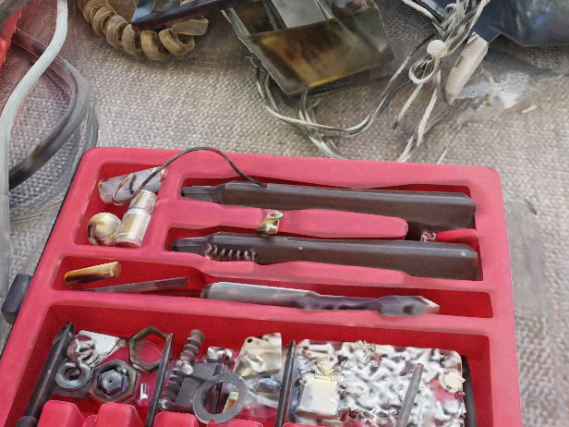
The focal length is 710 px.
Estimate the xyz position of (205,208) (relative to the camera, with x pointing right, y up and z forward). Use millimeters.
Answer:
(-25, 2, 221)

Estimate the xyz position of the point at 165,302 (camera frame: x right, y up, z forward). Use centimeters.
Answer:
(-3.3, -2.5, 19.9)

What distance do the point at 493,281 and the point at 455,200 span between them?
0.098 feet

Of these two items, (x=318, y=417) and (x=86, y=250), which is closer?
(x=318, y=417)

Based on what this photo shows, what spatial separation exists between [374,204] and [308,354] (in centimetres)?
5.3

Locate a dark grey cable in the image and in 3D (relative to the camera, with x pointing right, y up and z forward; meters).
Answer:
[77, 102], at (-0.073, 0.039, 0.249)

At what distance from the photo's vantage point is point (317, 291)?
8.12 inches

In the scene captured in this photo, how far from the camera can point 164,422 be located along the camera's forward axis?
0.580 feet

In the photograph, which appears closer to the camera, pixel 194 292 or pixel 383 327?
pixel 383 327

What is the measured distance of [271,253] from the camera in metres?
0.210

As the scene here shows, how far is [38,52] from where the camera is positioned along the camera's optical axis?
0.958 feet

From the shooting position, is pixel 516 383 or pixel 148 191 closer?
pixel 516 383

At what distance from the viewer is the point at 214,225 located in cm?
21.7

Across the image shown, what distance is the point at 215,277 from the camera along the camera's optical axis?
8.16 inches

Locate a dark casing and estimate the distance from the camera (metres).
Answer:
(287, 25), 0.278 metres

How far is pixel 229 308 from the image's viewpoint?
0.648ft

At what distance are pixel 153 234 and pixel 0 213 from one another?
51 mm

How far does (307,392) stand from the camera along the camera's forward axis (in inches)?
7.26

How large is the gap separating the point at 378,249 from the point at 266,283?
0.112ft
